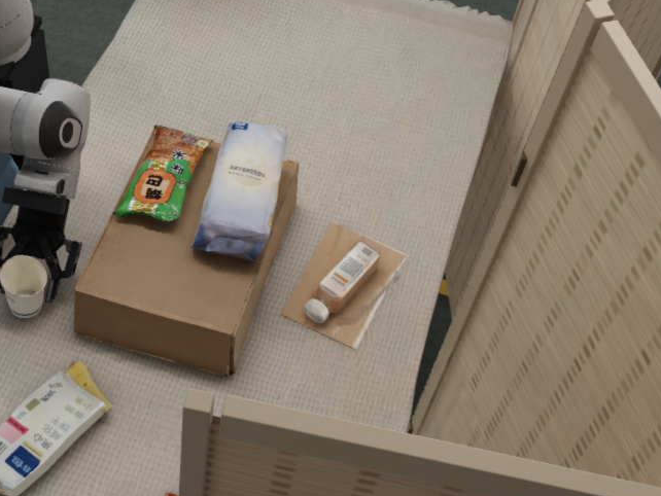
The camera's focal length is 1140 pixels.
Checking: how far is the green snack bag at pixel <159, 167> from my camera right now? It's roughly 6.0 ft from the lens.
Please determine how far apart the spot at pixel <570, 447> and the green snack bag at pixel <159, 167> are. 3.0 ft or so.
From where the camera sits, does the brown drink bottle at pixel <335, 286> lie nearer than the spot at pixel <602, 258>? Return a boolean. False
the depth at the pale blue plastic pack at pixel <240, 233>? 5.6 ft, roughly.
